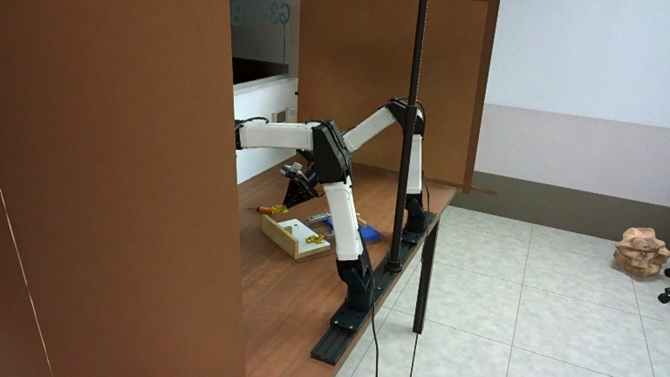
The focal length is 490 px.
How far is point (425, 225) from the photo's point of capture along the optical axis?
166.1cm

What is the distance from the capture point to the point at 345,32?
2089 mm

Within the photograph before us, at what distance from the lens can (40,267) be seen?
73.6 centimetres

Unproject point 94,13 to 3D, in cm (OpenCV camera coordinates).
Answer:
(-25.5, -18.5, 51.5)

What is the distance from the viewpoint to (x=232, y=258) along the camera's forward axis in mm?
554

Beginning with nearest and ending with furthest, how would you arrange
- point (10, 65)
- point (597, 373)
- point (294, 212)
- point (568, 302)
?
point (10, 65) → point (294, 212) → point (597, 373) → point (568, 302)

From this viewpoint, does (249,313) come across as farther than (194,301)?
Yes

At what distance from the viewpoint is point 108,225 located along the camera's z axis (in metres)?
0.63

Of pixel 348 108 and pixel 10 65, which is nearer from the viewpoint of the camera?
pixel 10 65

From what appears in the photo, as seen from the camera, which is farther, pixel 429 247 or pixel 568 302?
pixel 568 302

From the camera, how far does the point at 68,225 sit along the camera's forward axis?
0.67 metres

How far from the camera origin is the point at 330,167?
1.06 metres

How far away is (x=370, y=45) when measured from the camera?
205.6 cm

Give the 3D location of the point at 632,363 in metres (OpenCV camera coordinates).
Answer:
(1.373, 0.806, 2.242)

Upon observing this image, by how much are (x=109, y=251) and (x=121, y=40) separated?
28.6 centimetres

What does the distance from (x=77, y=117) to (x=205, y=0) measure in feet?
0.81

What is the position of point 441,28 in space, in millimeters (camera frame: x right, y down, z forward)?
(416, -624, 1895)

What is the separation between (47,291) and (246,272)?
2.164ft

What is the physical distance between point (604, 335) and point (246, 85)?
2.10 m

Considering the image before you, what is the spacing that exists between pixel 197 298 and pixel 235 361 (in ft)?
0.31

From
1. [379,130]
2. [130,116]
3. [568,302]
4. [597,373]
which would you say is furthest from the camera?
[568,302]

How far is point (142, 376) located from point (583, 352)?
2202mm

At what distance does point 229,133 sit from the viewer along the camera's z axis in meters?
0.49
